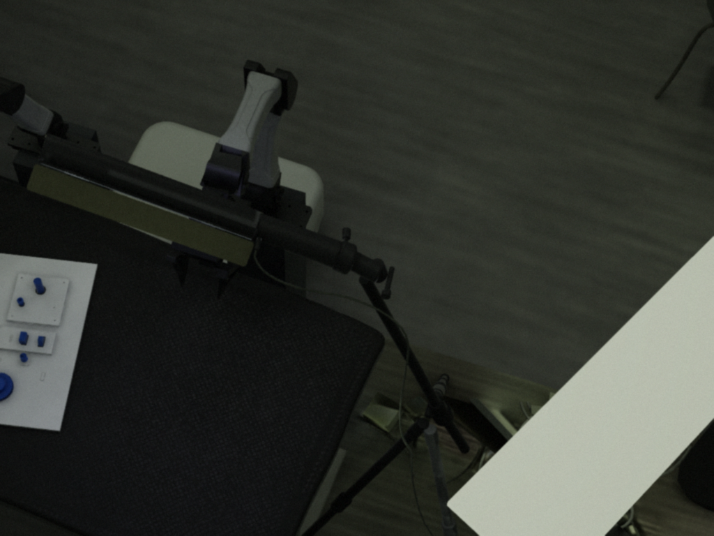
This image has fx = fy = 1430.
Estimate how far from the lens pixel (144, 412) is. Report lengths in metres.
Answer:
2.89 m.
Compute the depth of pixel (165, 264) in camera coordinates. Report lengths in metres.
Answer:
3.06 m.
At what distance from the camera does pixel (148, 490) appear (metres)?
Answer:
2.81 m.
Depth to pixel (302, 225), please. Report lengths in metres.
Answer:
3.10 m.
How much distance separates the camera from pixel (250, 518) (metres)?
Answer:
2.79 m.
